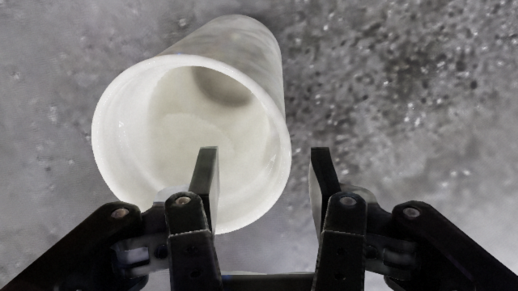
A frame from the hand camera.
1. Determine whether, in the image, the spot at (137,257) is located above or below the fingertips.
The spot at (137,257) appears below the fingertips in the image.
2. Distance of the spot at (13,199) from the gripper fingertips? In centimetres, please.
31.9 cm.
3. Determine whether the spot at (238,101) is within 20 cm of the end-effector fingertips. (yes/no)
yes
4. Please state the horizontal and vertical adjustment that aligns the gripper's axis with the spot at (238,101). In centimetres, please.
Go 1.7 cm to the left and 2.9 cm down.
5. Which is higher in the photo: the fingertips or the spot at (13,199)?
The fingertips are higher in the photo.
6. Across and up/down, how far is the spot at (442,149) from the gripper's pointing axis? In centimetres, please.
To line the gripper up with the spot at (442,149) in its own frame, it should move 13.7 cm to the right and 6.8 cm down.
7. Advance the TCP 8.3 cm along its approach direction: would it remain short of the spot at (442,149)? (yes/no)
yes
